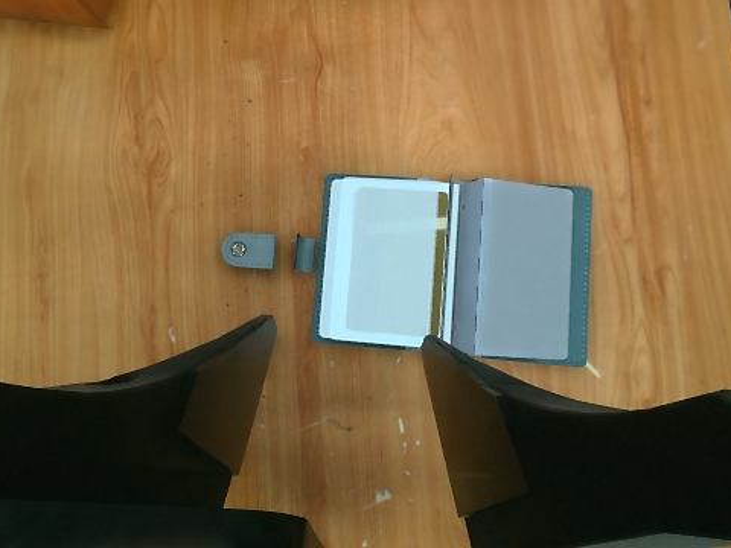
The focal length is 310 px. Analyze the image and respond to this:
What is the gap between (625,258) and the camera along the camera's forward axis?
0.615 feet

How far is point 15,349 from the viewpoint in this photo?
0.616ft

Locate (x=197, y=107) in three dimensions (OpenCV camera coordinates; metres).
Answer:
(-0.114, -0.111, 0.198)

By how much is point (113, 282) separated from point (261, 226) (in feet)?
0.342

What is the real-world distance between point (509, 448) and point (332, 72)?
0.220m

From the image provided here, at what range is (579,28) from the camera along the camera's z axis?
0.649 feet

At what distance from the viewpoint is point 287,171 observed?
194mm

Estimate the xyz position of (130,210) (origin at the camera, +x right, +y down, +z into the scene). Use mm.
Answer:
(-157, -42, 193)

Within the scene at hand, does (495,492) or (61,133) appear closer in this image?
(495,492)

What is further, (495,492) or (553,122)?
(553,122)

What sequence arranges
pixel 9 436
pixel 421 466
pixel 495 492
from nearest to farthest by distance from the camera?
pixel 9 436, pixel 495 492, pixel 421 466

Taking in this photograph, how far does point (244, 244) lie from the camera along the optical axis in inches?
7.11

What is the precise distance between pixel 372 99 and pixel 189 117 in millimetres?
122

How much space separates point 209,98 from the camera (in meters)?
0.198

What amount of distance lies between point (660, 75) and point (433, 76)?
0.134m

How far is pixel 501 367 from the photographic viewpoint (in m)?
0.184

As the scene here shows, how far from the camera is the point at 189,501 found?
0.080 m
